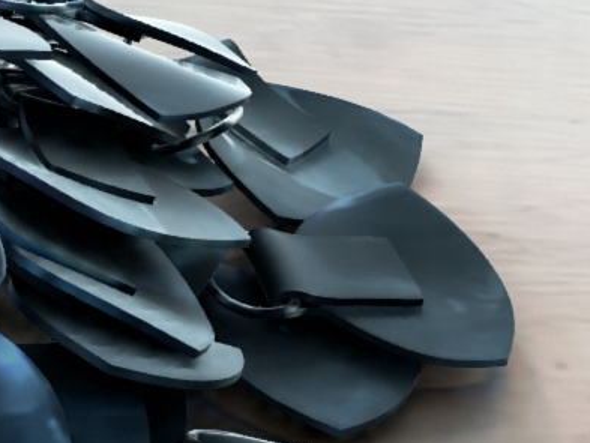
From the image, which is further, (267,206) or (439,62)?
(439,62)

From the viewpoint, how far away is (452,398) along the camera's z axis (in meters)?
0.527

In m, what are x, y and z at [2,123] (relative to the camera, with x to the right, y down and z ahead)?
(-0.054, -0.018, 0.539)

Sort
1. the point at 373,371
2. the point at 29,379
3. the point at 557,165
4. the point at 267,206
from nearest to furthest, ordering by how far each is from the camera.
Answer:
1. the point at 29,379
2. the point at 373,371
3. the point at 267,206
4. the point at 557,165

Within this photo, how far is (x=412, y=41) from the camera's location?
0.638 metres

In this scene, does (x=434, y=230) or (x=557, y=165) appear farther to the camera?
(x=557, y=165)

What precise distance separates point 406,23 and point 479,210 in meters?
0.076

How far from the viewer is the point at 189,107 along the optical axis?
0.535 m

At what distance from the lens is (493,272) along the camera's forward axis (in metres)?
0.550

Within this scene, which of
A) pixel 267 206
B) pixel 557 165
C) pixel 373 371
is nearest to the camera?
pixel 373 371

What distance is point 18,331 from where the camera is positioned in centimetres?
53.2

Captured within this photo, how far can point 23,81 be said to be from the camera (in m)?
0.543

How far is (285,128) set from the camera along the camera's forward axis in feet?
1.924

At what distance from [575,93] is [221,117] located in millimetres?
86

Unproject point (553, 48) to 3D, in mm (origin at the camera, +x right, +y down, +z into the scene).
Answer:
(57, -38, 641)

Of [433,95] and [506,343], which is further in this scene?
[433,95]

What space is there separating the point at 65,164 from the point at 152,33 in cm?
5.7

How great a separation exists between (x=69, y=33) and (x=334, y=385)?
0.083m

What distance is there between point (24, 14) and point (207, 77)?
0.119 feet

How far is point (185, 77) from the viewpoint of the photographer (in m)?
0.545

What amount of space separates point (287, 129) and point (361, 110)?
0.021 metres

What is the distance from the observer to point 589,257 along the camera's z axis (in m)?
0.571

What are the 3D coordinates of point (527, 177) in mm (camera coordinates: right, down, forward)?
(47, -9, 594)
